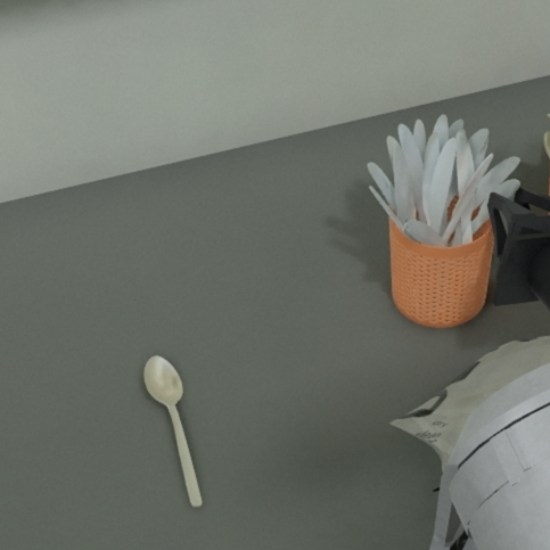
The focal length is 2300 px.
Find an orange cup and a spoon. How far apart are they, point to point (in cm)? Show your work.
Orange cup: pixel (451, 315), depth ≈ 198.1 cm
Spoon: pixel (158, 386), depth ≈ 194.7 cm
Offset in the image plane ≈ 25.7 cm
Depth offset = 198.1 - 194.7 = 3.4 cm
Total distance = √(offset in the image plane² + depth offset²) = √(25.7² + 3.4²) = 25.9 cm
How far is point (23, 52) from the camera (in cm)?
197.5
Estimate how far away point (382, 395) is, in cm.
194.4
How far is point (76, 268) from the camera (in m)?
2.041
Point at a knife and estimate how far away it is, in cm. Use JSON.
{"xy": [445, 162], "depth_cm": 194.2}
